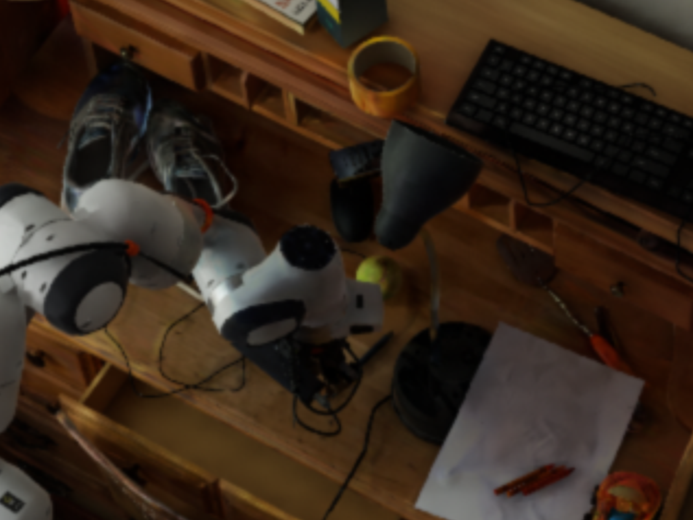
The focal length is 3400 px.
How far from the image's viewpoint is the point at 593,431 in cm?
449.5

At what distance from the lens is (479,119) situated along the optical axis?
13.972 feet

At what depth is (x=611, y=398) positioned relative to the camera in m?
4.499

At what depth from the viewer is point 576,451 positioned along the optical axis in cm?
449.4

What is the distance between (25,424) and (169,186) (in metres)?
0.583

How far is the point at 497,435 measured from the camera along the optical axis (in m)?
4.483

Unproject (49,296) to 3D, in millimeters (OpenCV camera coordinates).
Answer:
(-341, 41, 3886)

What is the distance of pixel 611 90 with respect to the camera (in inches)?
167.47

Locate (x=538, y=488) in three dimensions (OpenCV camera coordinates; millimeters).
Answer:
(253, 300, 4469)

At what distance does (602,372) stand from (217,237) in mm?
578

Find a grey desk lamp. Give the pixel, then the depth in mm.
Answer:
[431, 162], 4136 mm

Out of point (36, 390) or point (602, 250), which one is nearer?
point (602, 250)

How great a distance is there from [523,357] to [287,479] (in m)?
0.400

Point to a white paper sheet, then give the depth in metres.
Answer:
(514, 376), 4.477 metres

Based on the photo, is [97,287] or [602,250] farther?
[602,250]

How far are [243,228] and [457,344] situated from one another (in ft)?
1.241

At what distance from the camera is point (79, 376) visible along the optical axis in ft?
15.638

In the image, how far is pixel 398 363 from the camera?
14.835 feet

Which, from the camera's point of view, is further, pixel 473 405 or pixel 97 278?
pixel 473 405
